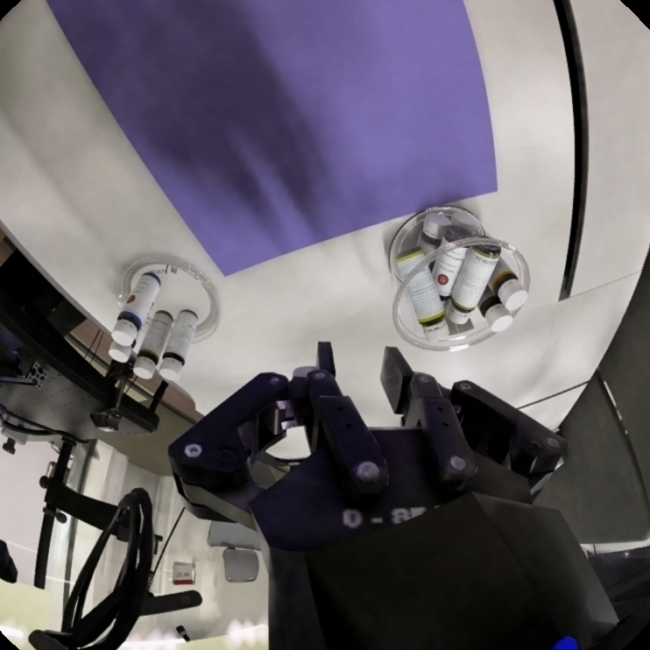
Depth check: which is nearer the camera, the white bottle at 154,346 or the surface at 23,406?
The white bottle at 154,346.
Compute the norm of the vector from the surface at 293,484 to the white bottle at 154,346.
26.2 cm.
Depth to the surface at 95,201, please.
20.5 cm.
